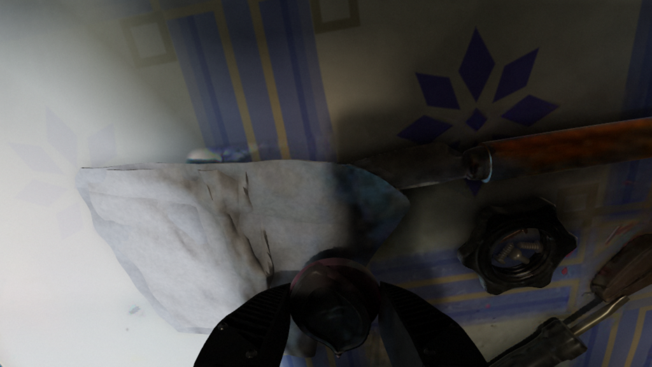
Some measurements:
Input: Is the black plastic lock nut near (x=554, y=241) found on the right side of the jaws from the camera's view?
Output: yes
Input: Before grasping the dark grey screwdriver, what lateral and vertical alignment move is needed?
Output: right 15.5 cm, down 5.8 cm
Input: how far ahead of the gripper tips is the dark grey screwdriver along its axis
Output: ~3.7 cm
